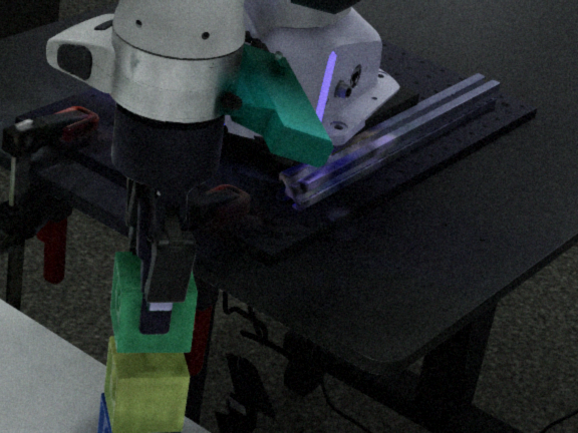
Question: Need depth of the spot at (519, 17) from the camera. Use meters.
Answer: It's 1.85 meters away.

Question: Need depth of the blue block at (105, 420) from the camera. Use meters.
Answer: It's 1.18 meters away.

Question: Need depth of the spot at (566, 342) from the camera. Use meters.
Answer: It's 2.58 meters away.

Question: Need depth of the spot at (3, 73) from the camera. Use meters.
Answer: It's 1.52 meters away.

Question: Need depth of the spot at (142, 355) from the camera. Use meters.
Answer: It's 1.15 meters away.

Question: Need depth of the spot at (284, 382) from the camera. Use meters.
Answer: It's 2.33 meters away.

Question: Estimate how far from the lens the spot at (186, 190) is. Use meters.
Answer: 1.03 meters from the camera.

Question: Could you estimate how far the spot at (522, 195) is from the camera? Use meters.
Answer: Looks like 1.46 meters.

